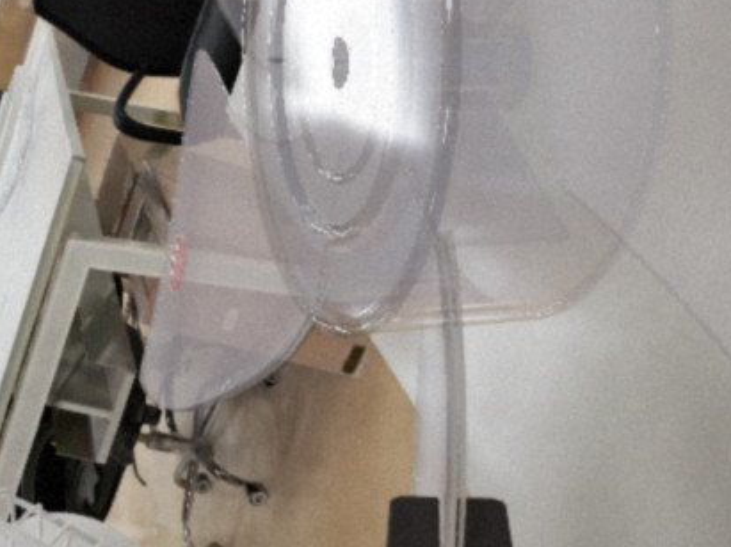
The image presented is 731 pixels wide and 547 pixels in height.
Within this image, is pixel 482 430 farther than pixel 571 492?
Yes

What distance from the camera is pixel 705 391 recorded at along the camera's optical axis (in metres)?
0.355

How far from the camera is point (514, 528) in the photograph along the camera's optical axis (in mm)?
433

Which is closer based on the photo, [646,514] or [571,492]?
[646,514]

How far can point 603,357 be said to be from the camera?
40.9cm

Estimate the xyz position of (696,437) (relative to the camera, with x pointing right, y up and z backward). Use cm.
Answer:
(10.0, -5.0, -35.3)

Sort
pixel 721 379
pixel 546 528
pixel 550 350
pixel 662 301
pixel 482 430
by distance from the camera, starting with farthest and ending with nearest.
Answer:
pixel 482 430 → pixel 550 350 → pixel 546 528 → pixel 662 301 → pixel 721 379

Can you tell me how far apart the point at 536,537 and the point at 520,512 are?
0.016 meters

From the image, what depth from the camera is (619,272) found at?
0.413m

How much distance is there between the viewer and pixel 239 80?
104.5 centimetres

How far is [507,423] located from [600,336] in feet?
0.207

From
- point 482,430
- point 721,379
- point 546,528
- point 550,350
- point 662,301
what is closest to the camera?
point 721,379

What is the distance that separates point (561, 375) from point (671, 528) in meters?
0.090

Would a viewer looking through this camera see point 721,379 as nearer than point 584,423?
Yes

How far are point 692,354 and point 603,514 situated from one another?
0.206 ft

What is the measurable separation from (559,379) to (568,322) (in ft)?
0.071

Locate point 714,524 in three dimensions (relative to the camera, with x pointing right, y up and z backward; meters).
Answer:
(0.100, -0.072, -0.336)

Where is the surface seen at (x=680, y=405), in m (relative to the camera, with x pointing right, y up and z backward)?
(0.098, -0.041, -0.364)

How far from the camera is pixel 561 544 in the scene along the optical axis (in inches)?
15.88

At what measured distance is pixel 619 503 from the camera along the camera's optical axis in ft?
1.244

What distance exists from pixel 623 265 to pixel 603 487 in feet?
0.258

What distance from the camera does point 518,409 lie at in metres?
0.453

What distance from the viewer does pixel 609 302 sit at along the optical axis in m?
0.415
